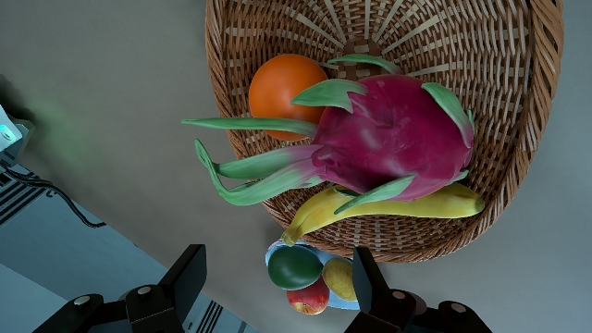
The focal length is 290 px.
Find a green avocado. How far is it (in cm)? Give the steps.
Position in the image: (302, 267)
Opposite edges: (270, 256), (317, 279)
Size in pixels = sqrt((317 - 270)^2 + (279 - 256)^2) = 52 px
True size ≈ 8.0 cm
Depth = focal length * true size / size in pixels = 290 * 8.0 / 52 = 44.6 cm
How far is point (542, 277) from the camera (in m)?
0.379
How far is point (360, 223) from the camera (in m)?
0.362
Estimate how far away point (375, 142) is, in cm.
18.4
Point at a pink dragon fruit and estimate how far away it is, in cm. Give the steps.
Position in the image: (395, 121)
Opposite edges: (218, 192), (456, 96)
Size in pixels = sqrt((456 - 218)^2 + (192 - 96)^2) = 257 px
True size ≈ 16.9 cm
Depth = focal length * true size / size in pixels = 290 * 16.9 / 257 = 19.1 cm
